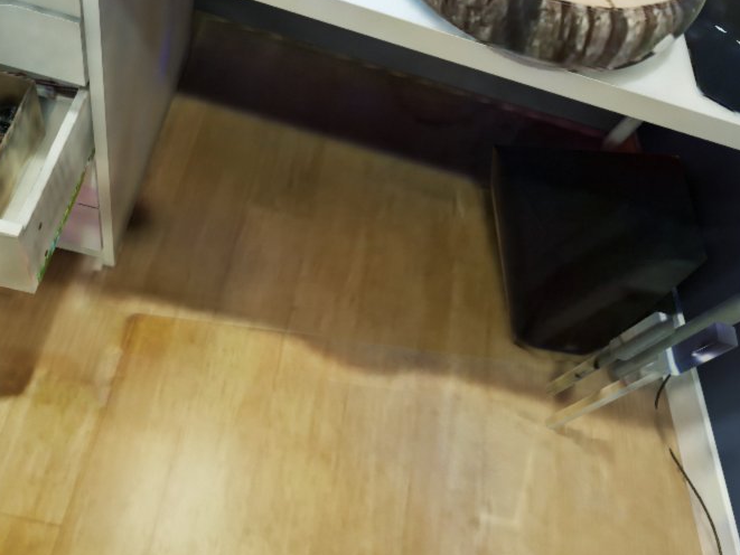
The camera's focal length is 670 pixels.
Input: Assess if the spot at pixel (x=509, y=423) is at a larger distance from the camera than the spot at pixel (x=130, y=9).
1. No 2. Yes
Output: 2. Yes
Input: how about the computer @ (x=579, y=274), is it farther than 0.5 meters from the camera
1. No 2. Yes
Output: 2. Yes
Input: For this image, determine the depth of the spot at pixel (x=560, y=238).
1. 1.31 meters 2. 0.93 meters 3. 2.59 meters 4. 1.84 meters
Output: 1. 1.31 meters
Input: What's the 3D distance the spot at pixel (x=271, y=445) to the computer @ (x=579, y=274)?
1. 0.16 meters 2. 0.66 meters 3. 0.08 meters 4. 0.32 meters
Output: 2. 0.66 meters
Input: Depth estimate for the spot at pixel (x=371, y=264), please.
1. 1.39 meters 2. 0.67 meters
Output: 1. 1.39 meters
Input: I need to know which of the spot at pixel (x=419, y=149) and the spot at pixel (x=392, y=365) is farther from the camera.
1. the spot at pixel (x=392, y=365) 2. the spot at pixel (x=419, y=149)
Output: 2. the spot at pixel (x=419, y=149)
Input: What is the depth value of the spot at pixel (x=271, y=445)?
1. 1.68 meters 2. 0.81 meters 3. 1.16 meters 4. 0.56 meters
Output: 3. 1.16 meters
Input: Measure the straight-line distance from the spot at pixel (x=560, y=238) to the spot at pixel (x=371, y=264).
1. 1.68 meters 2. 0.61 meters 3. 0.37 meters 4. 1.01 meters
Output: 3. 0.37 meters
